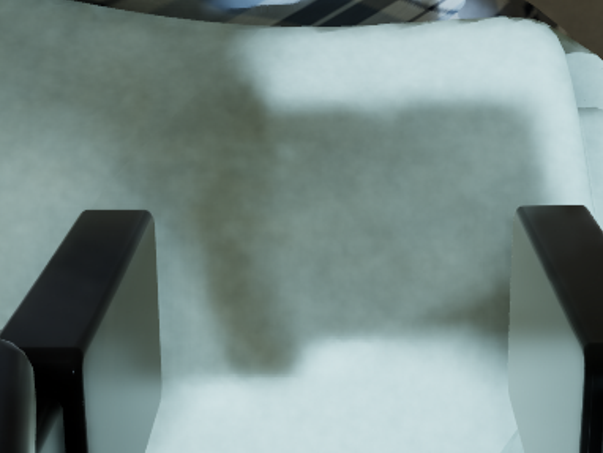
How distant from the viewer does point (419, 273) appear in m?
0.15

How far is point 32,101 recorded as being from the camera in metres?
0.15

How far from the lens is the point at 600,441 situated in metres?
0.09

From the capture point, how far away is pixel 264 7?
0.604 ft

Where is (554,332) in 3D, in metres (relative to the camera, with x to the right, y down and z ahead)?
(0.021, 0.009, 0.096)

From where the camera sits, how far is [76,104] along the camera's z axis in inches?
5.93

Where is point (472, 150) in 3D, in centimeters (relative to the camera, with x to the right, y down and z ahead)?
(2.3, -1.0, 15.5)

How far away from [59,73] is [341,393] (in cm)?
5.5

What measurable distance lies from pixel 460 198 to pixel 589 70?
0.03m

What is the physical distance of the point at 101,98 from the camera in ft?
0.50

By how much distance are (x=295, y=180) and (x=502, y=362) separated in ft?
0.12

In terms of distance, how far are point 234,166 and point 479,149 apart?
0.03m

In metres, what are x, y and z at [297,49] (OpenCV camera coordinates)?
(-0.001, -0.024, 0.159)

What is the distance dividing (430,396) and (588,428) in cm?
6.7

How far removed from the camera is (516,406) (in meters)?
0.12

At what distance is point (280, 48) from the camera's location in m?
0.16

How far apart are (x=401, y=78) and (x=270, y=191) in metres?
0.03

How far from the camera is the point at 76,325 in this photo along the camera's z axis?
9.0cm

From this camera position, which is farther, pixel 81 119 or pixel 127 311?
pixel 81 119
